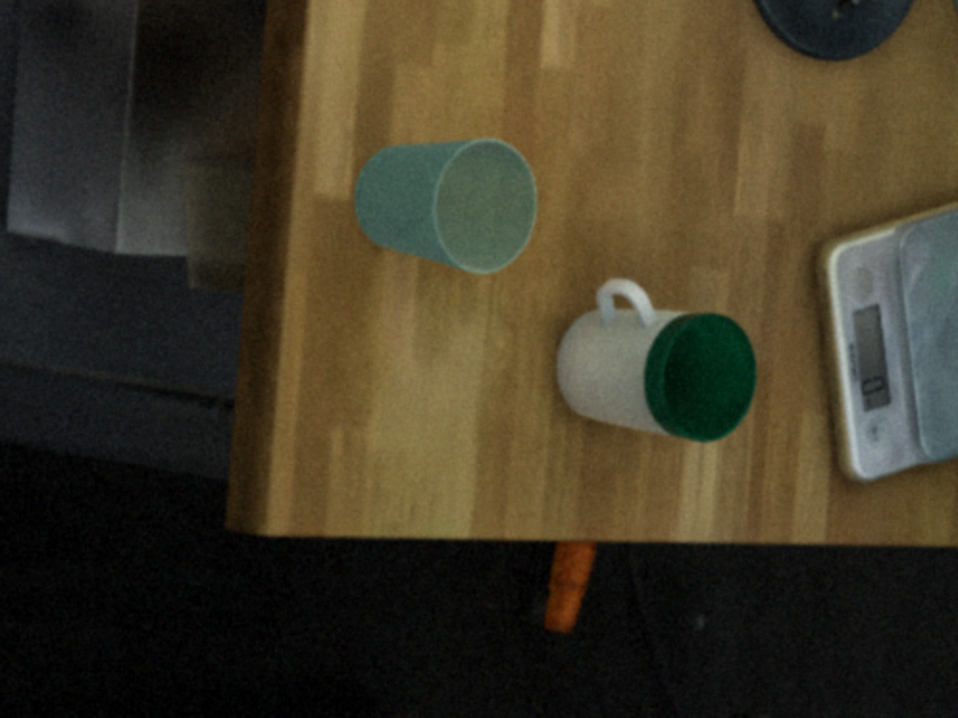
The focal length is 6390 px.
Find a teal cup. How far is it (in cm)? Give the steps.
Pixel: (470, 222)
Edges: (356, 205), (536, 205)
Apparent size = 536 - 356 = 180 px
Physical size ~ 10.3 cm
Depth = focal length * physical size / apparent size = 6390 * 10.3 / 180 = 365.6 cm
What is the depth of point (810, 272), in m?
3.876
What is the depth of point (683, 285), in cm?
380.7
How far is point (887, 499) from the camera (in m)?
3.926
